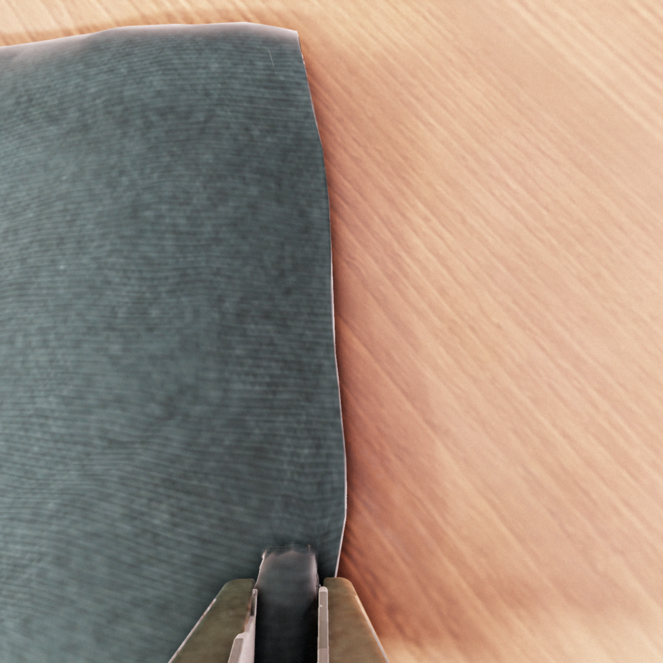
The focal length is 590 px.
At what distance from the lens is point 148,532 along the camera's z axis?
9.4 cm

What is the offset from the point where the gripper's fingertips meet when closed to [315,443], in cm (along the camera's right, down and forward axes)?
(0.4, -2.4, 0.6)

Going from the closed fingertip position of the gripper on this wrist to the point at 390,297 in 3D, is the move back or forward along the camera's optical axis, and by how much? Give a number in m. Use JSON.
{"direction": "forward", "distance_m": 0.024}

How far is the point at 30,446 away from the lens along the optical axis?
3.96 inches

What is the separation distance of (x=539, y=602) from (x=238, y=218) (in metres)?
0.083

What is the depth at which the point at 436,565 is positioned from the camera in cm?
10.0

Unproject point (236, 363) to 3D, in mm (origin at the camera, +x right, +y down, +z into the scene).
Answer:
(-16, 5, 100)

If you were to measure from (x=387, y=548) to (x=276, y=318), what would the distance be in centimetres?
4.4

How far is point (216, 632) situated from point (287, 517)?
0.080 feet

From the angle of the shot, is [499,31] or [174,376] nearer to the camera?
[174,376]

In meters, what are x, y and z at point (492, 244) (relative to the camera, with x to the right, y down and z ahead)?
(0.031, -0.017, 0.112)

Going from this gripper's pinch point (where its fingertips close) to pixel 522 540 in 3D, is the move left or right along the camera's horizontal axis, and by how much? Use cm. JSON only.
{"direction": "right", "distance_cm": 3.9}

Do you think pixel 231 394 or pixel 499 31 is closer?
pixel 231 394

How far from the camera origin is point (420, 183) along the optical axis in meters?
0.117

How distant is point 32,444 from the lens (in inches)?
3.96

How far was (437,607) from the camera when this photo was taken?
3.89 inches

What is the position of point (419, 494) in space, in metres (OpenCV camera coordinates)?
(0.016, 0.029, 0.103)

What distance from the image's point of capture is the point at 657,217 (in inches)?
4.31

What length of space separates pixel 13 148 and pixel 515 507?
0.113 m

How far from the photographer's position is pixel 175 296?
10.3 cm

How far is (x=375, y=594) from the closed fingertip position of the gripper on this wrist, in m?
0.019

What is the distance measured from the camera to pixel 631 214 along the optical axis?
4.34 inches

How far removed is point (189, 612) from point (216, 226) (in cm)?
6.4

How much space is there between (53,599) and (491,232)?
0.099m

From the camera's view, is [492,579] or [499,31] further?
[499,31]
